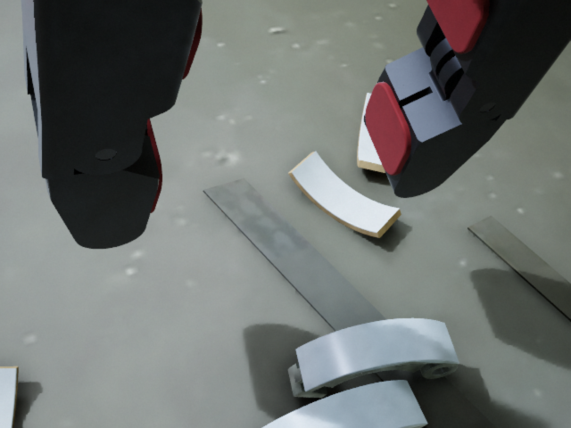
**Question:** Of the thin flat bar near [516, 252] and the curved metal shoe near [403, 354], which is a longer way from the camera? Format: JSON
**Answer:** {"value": "thin flat bar"}

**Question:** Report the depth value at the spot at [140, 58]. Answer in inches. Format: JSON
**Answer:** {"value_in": 6.6}

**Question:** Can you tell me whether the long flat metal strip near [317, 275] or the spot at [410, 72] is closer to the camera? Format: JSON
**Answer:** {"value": "spot at [410, 72]"}

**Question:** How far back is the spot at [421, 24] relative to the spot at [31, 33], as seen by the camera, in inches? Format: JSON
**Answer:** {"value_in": 3.5}

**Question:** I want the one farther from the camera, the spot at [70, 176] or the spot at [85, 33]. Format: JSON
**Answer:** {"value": "spot at [70, 176]"}

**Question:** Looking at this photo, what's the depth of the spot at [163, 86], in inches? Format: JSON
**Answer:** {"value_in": 7.1}

